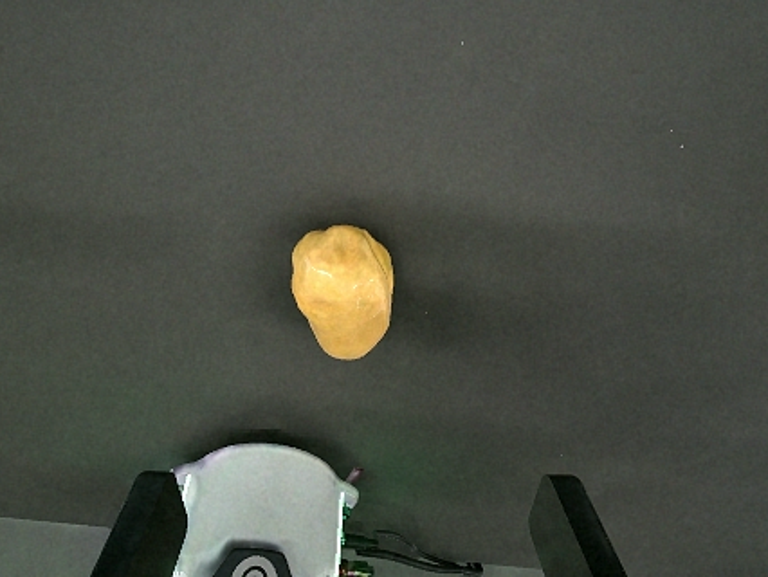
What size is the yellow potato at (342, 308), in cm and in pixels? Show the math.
True size ≈ 8.5 cm
Opposite edges: (342, 225), (342, 358)
Apparent size = 358 − 225 = 133 px
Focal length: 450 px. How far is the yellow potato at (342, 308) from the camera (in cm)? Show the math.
Distance from the camera = focal length × true size ÷ apparent size = 450 × 8.5 ÷ 133 = 28.8 cm
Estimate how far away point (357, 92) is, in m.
0.249
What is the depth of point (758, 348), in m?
0.372
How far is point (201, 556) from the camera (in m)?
0.357
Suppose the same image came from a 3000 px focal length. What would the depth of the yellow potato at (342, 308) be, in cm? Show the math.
Distance from the camera = focal length × true size ÷ apparent size = 3000 × 8.5 ÷ 133 = 191.7 cm
